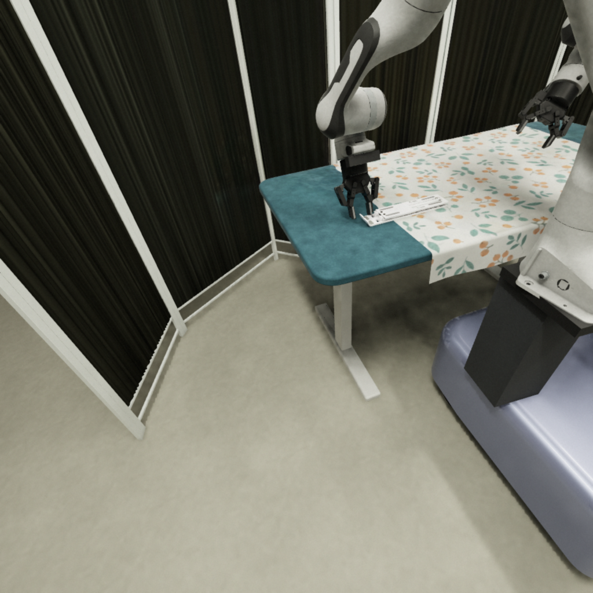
**For this image, determine the depth of the spot at (37, 264). I need it in cm. Number only.**
90.3

**Let me know whether the spot at (129, 478) is farther from the camera than 300 cm.**
No

**Tell me the distance from the viewpoint to the white stand at (398, 212). I need it in cm. Number only.**
98.4

**How far does the camera sit from the spot at (108, 60)? I need it in cm. Number only.**
107.8

**camera to the spot at (273, 154) distance pls
I need it in cm. Number only.**
170.0

**Give me the range from the camera to the spot at (209, 319). I need it in cm. Number only.**
181.1

**The spot at (577, 212) — depth? I need it in cm. Number only.**
58.5

